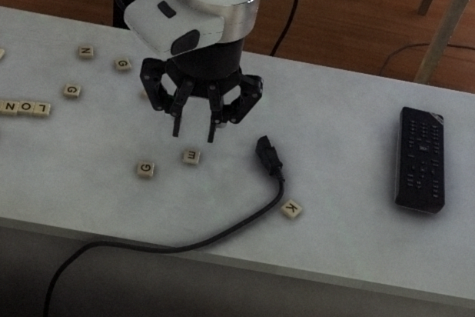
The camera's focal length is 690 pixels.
The black remote control near (425, 135) width, in centimetres? Leave out the unit.

6.0

Checking: how far is the black power cable near (261, 148) from my camera right now, in centimetres? Leave out the unit.

86.3

